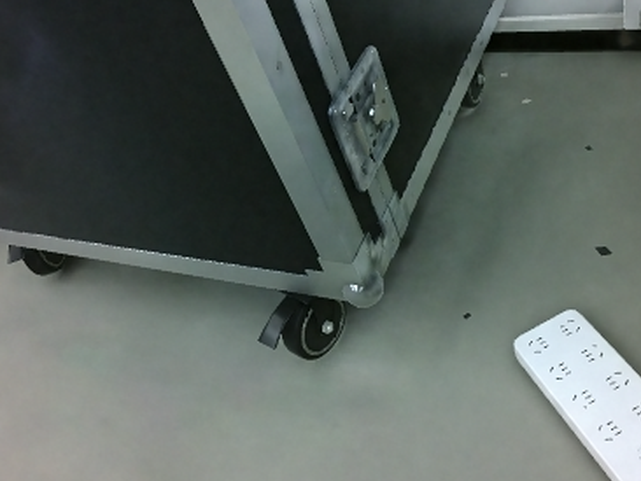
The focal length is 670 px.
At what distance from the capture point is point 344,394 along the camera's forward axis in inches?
34.35

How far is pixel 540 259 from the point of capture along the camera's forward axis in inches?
35.81

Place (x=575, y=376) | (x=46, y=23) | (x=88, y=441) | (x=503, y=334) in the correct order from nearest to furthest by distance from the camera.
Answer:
(x=46, y=23)
(x=575, y=376)
(x=503, y=334)
(x=88, y=441)

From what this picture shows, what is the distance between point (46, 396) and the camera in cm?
104.6

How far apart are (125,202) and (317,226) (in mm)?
276

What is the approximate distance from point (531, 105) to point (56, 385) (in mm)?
889

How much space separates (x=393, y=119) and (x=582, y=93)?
51.4cm

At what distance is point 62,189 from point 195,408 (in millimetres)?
340

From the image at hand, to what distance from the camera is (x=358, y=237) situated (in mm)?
734

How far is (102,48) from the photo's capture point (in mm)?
623

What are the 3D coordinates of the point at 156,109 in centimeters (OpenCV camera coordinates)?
(-16.1, -13.0, 66.1)

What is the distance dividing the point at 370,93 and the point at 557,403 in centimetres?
39.5

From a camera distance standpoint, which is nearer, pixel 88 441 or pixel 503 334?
pixel 503 334

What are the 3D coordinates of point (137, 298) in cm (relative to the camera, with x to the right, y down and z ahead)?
(-29.9, 9.2, 112.9)

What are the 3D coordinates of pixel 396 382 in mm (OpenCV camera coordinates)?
(97, 177, 858)

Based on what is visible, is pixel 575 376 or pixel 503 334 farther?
pixel 503 334

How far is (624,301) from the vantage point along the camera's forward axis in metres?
0.825

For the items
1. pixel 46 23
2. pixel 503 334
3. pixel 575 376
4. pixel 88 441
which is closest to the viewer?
pixel 46 23

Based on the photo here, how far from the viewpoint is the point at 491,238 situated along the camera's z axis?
963 millimetres

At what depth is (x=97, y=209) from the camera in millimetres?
883

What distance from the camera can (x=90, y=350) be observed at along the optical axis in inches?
42.57

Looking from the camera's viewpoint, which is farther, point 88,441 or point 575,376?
point 88,441

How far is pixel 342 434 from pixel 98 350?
44.5 centimetres
